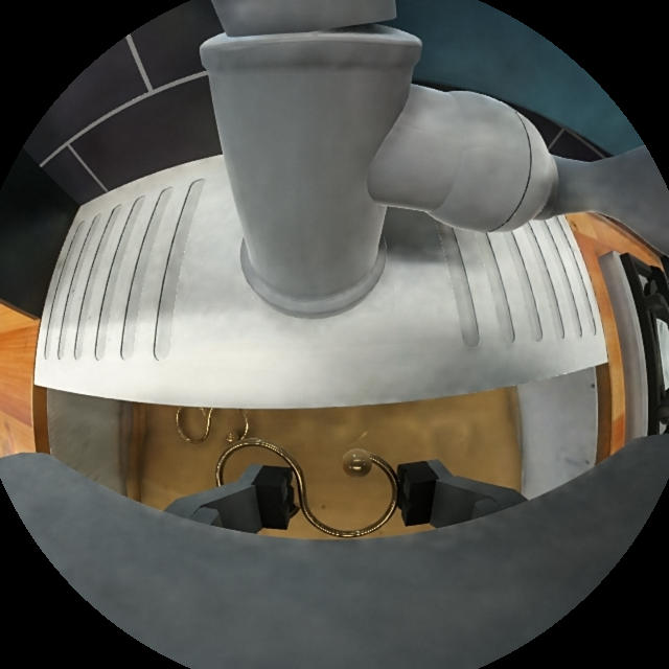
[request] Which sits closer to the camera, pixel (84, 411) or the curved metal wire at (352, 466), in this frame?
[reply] curved metal wire at (352, 466)
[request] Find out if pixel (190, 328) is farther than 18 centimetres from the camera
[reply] nope
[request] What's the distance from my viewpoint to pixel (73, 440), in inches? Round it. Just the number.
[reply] 3
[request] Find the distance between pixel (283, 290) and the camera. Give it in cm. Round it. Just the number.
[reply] 7
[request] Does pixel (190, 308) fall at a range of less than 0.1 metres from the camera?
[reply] yep
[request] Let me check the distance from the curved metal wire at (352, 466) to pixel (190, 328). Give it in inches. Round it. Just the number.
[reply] 3
